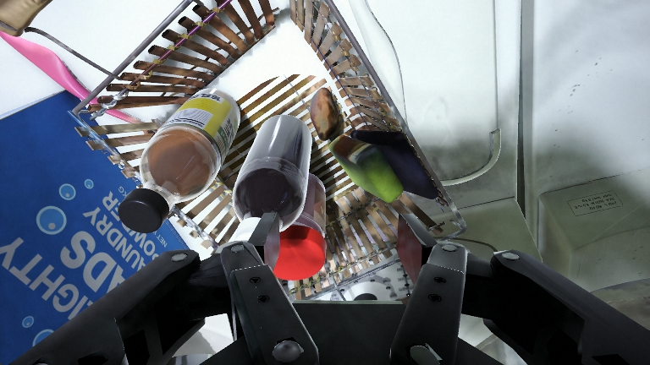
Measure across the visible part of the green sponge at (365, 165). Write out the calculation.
True size ≈ 9.6 cm
Edges: (343, 135), (392, 201)
Apparent size = √((392 - 343)² + (201 - 135)²) = 82 px
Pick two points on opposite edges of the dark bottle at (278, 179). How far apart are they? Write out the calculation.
True size ≈ 6.4 cm
Edges: (237, 175), (308, 182)
Apparent size = √((308 - 237)² + (182 - 175)²) = 71 px
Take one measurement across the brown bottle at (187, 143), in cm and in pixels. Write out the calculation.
True size ≈ 6.2 cm
Edges: (165, 122), (218, 173)
Apparent size = √((218 - 165)² + (173 - 122)²) = 74 px
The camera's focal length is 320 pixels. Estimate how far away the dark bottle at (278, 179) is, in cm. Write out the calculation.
Distance = focal length · true size / apparent size = 320 · 6.4 / 71 = 28.8 cm
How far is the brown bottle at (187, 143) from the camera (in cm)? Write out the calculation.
Distance = focal length · true size / apparent size = 320 · 6.2 / 74 = 26.8 cm
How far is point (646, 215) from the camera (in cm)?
39.7
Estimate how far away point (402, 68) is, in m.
0.342
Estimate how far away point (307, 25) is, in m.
0.308
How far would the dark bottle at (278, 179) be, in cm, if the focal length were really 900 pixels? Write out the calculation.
Distance = focal length · true size / apparent size = 900 · 6.4 / 71 = 81.1 cm
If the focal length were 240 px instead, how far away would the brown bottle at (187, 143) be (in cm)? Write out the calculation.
Distance = focal length · true size / apparent size = 240 · 6.2 / 74 = 20.1 cm
